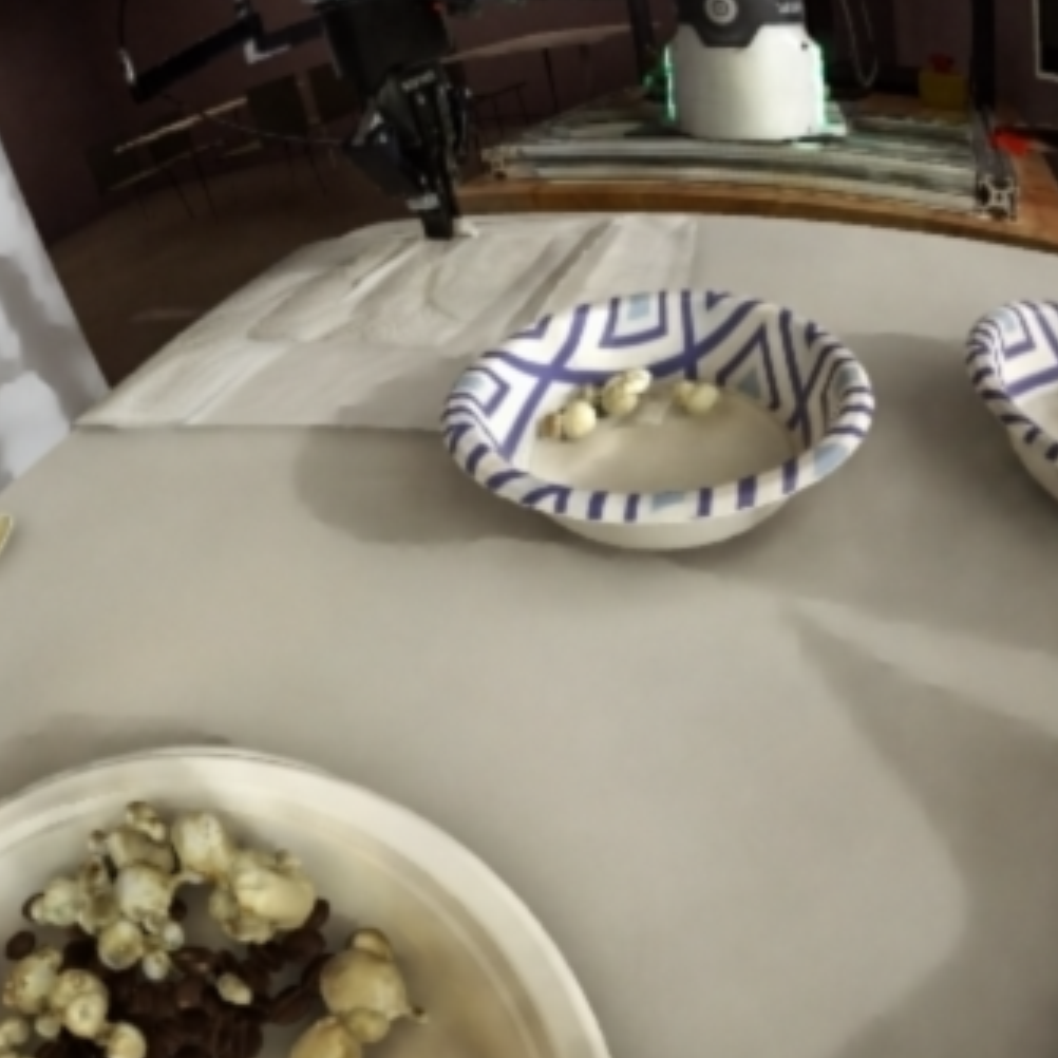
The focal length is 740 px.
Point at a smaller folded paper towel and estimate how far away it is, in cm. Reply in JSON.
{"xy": [426, 277], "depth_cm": 44.6}
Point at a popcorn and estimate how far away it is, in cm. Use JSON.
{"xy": [150, 901], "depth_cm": 15.3}
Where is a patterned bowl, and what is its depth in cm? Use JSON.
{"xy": [688, 479], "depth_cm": 25.0}
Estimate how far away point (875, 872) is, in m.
0.136
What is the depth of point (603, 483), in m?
0.259
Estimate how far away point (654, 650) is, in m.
0.201
